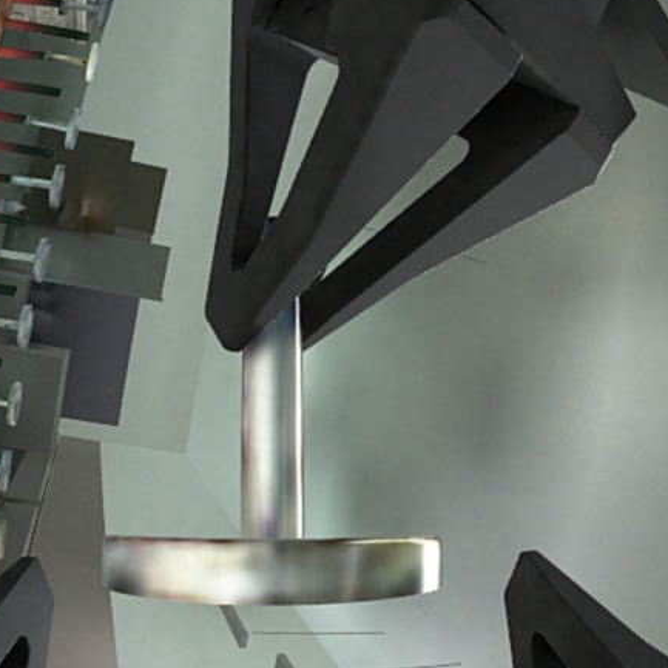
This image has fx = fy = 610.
fingertips to point [349, 22], forward component along the approach axis only? 21 millimeters
State the up/down offset of point [300, 250] from the gripper's pointing line in the gripper's frame. up by 54 millimeters
To line the hand up with point [349, 22], how far left or right, and how far up or down? right by 10 millimeters, then up by 91 millimeters
How much does the wrist need to advance for the fingertips to be even with point [300, 250]? 25 millimeters
lateral delta fingertips to point [300, 250] right by 4 millimeters
